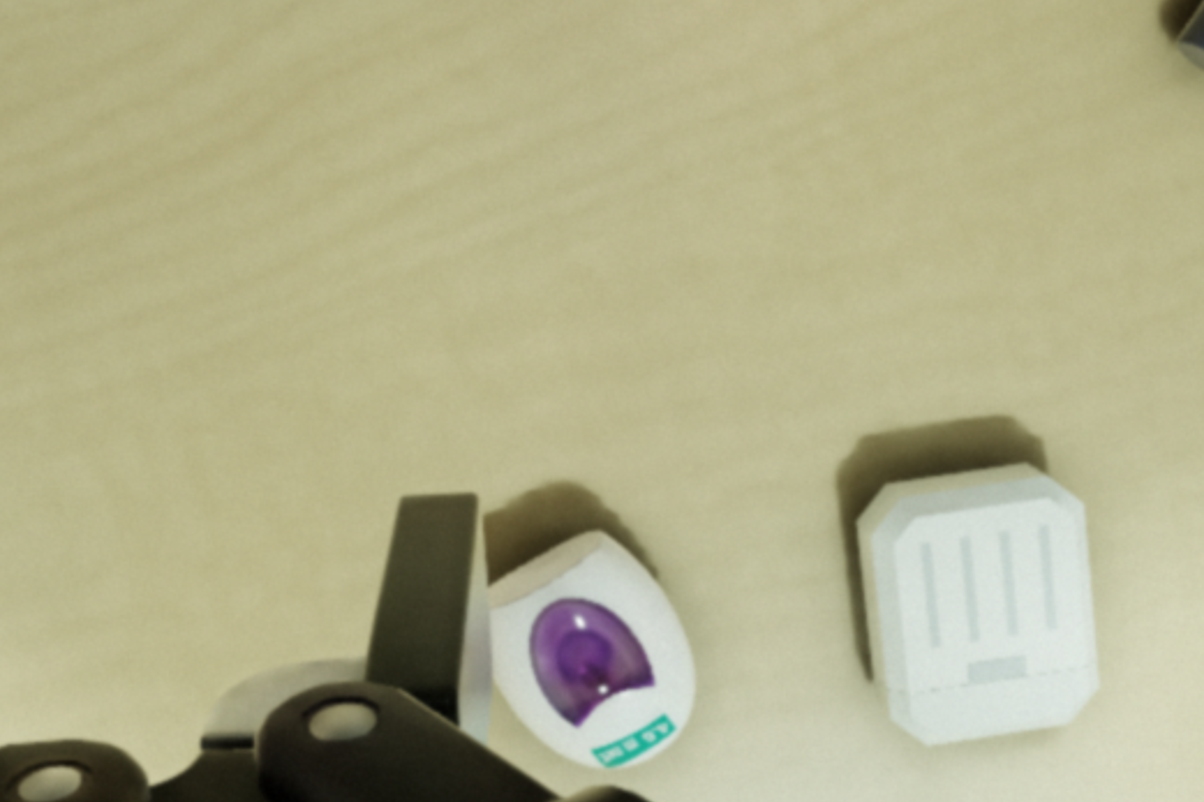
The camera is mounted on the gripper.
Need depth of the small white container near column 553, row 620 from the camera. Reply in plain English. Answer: Around 0.342 m.
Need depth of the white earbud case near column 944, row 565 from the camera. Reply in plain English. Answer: Around 0.344 m.
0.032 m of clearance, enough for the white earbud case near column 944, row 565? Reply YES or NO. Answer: NO
